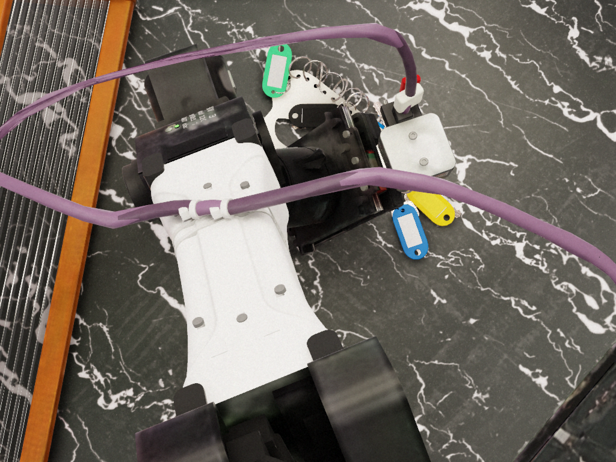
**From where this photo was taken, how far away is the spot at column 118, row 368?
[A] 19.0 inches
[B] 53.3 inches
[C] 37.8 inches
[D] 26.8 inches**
D

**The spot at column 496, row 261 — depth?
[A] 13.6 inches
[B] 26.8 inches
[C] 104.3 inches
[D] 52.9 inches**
B

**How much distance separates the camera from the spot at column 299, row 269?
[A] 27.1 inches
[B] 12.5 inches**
A

